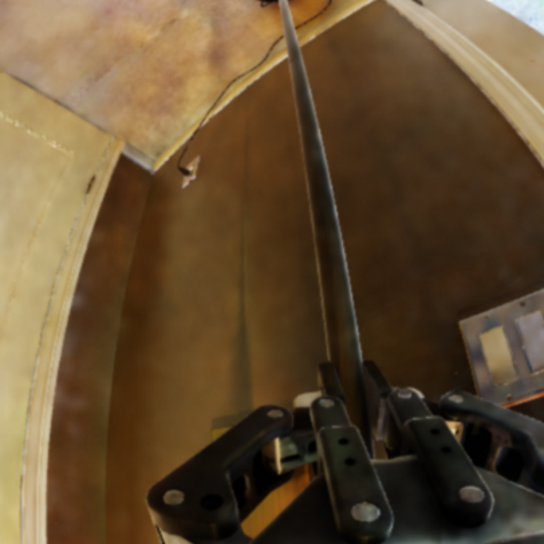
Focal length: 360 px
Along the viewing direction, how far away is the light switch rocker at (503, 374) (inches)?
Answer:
About 12.4 inches.
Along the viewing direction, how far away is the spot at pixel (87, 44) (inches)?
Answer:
About 40.3 inches.
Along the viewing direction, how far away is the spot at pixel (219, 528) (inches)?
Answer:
About 2.6 inches.
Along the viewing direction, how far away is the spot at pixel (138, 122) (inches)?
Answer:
About 52.9 inches.
